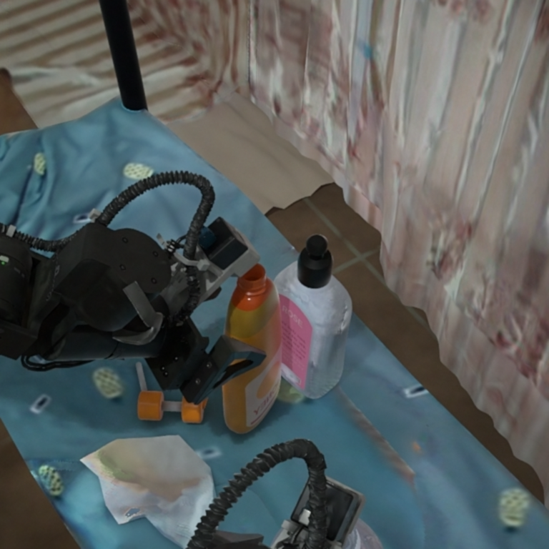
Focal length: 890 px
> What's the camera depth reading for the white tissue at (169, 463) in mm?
Estimated at 914 mm.
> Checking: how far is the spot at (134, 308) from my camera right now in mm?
The camera is 661 mm from the spot at (134, 308).
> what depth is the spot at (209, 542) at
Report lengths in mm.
Roughly 413 mm from the viewpoint.
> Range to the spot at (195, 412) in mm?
Roughly 926 mm from the viewpoint.
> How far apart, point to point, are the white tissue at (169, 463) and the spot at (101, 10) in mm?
Approximately 553 mm.
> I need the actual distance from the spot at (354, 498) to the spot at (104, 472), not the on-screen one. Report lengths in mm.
Approximately 455 mm.
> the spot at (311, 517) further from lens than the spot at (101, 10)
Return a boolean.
False
